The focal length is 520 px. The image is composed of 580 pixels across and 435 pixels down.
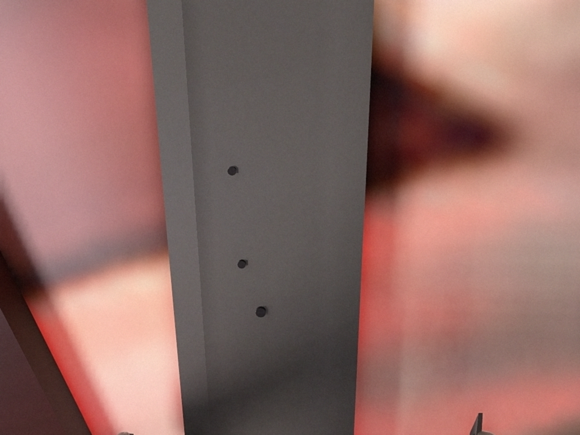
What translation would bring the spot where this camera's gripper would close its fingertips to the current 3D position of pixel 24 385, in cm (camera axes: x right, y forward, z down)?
(-5.4, 0.0, -1.3)

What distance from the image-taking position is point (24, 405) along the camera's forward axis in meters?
0.10

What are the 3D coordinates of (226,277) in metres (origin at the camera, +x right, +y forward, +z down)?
(-0.011, 0.088, 0.010)

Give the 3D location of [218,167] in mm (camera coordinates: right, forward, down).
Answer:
(-11, 82, -8)

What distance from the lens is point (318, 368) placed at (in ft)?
0.30

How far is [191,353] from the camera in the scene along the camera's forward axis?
9.3 cm

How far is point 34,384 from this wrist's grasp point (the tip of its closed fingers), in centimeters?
5.3

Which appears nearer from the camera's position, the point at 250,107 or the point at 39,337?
the point at 250,107

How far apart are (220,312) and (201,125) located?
3.3 centimetres

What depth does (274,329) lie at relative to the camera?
0.09 m

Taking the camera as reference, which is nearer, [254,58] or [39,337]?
[254,58]

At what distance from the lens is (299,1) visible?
0.240ft

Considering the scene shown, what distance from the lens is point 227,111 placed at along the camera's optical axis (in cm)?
7.9

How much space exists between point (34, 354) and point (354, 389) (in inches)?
2.43

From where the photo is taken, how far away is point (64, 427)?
0.339 ft

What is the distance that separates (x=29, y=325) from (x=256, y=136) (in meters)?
0.06

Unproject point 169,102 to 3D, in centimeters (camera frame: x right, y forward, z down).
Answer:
(-1.8, 7.8, -1.7)

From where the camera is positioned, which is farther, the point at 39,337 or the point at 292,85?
the point at 39,337

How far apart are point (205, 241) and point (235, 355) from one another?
0.02m

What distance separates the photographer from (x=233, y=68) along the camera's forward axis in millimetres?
77

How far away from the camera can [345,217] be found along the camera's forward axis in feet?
0.27

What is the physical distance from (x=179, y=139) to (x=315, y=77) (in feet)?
0.07
